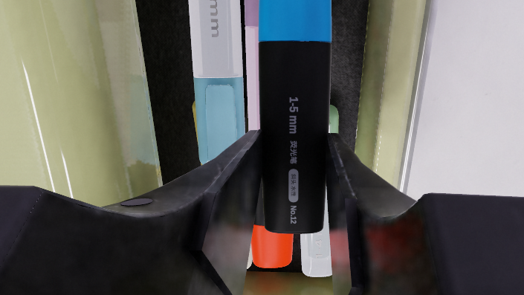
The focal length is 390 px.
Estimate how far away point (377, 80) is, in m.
0.167
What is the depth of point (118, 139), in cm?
12.1
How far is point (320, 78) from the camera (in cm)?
13.9
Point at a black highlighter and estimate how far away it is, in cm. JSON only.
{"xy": [281, 99], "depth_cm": 13.9}
